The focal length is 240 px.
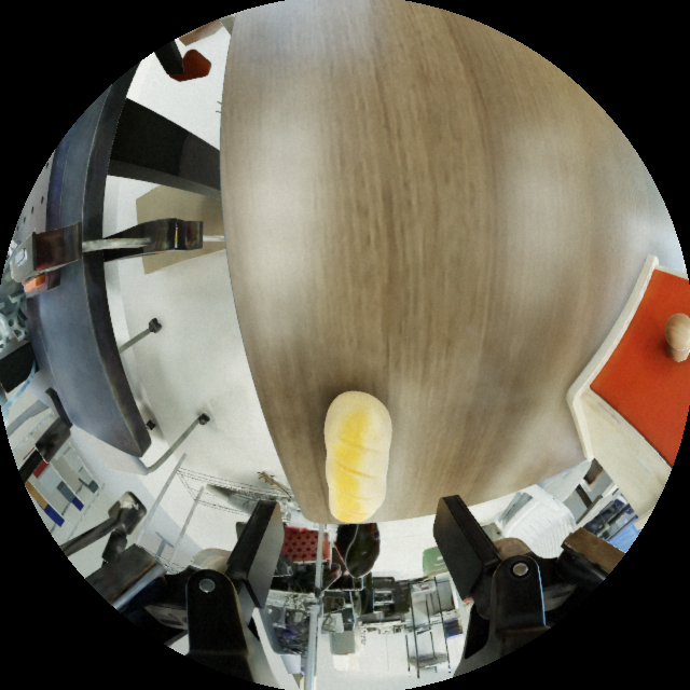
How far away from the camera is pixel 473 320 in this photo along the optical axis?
0.303 ft

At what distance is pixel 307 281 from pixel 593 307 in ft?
0.527

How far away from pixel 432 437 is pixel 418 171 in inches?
4.91

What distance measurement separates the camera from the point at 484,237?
79 millimetres

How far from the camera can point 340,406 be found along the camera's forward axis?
9.1cm

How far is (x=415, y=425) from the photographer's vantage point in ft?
0.374

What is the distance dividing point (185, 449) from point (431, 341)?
160.4 centimetres

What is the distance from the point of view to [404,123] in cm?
6.2

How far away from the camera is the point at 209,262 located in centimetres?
75.5

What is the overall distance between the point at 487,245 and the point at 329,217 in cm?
6.4

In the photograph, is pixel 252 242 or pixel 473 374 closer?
pixel 252 242

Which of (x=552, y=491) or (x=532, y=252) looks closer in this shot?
(x=532, y=252)

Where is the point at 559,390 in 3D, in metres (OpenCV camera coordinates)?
(0.135, 0.029, 0.108)

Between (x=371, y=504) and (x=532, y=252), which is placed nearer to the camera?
(x=532, y=252)

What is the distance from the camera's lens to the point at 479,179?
0.227 feet

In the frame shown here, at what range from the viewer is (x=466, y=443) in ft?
0.397

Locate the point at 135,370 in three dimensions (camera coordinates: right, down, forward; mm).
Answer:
(-1139, 138, 956)
